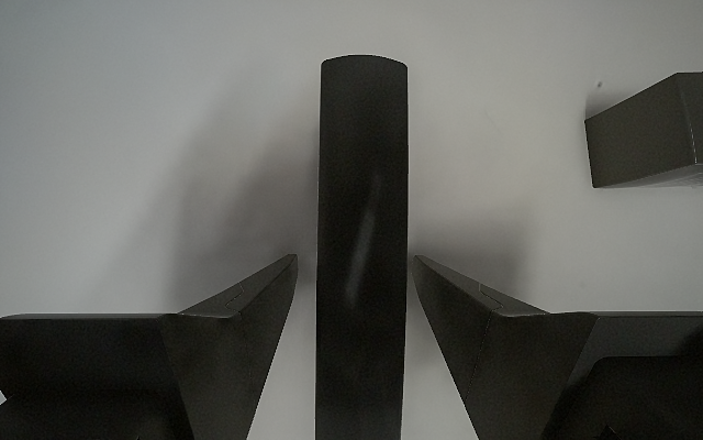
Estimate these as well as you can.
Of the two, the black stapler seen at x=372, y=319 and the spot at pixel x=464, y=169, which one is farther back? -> The spot at pixel x=464, y=169 is deeper.
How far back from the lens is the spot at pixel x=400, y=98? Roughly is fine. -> Maybe 0.07 metres.
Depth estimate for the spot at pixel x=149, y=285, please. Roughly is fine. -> Approximately 0.12 metres.
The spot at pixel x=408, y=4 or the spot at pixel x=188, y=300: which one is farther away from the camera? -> That would be the spot at pixel x=408, y=4.
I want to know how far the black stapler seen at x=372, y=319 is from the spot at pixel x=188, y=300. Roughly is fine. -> Approximately 0.10 metres.
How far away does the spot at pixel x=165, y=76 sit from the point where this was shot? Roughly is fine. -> 0.13 metres, roughly.
